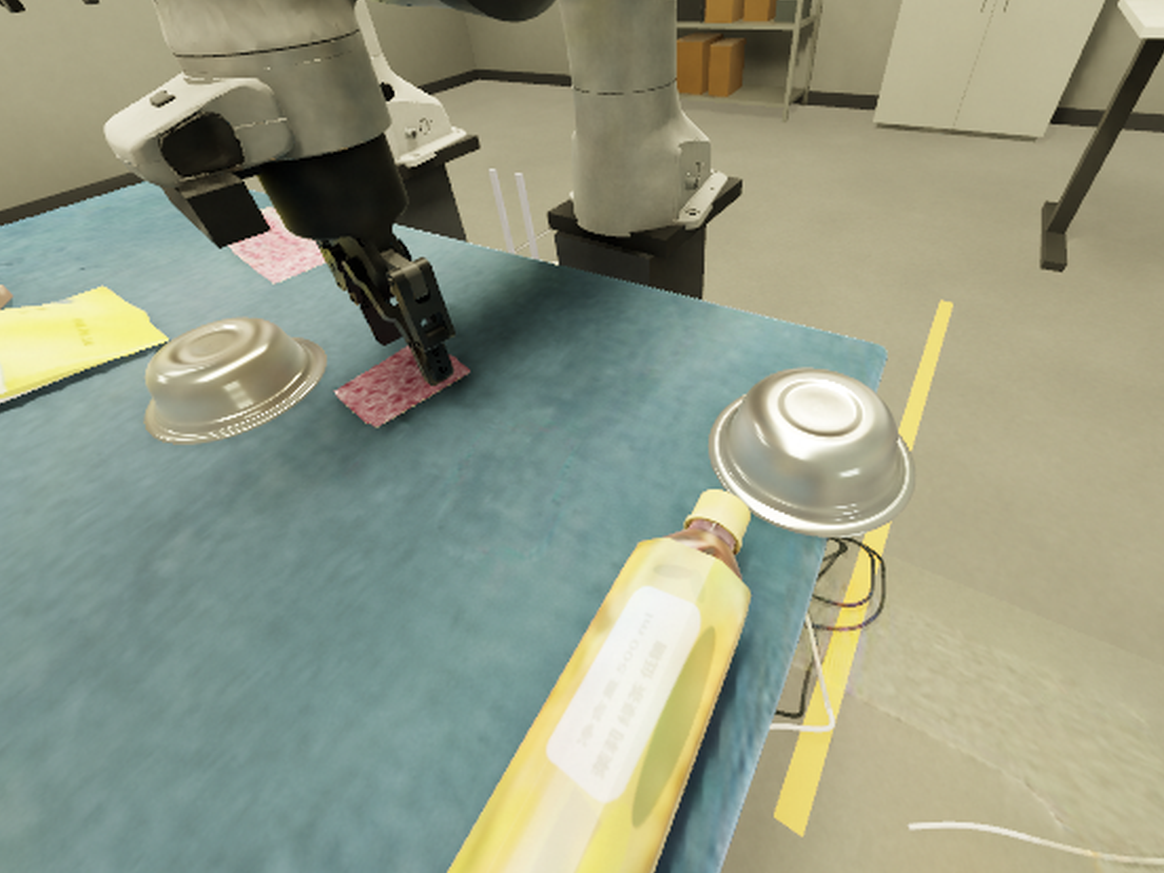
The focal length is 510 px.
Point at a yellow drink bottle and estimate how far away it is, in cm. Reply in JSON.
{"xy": [658, 669], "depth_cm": 19.7}
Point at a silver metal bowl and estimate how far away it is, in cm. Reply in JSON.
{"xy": [825, 435], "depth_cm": 30.4}
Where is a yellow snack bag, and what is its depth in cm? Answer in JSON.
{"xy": [100, 325], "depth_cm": 48.2}
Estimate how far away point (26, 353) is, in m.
0.436
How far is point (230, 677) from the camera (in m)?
0.261
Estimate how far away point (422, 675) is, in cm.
25.7
